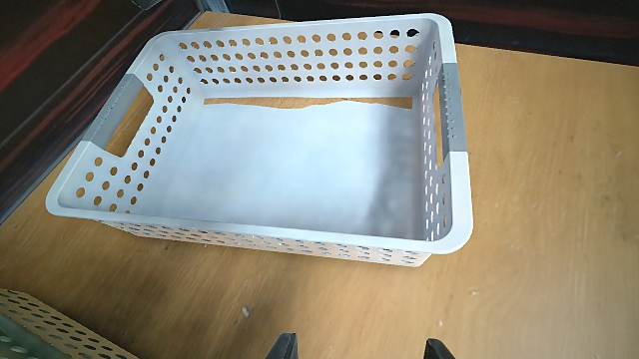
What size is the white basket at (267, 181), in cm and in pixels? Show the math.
Real span ~ 29.8 cm
Edge pixels: (66, 163), (466, 137)
Span in pixels = sqrt((466 - 66)**2 + (163 - 137)**2) = 401 px
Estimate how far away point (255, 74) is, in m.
0.323
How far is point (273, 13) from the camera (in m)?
0.498
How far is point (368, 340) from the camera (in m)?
0.207
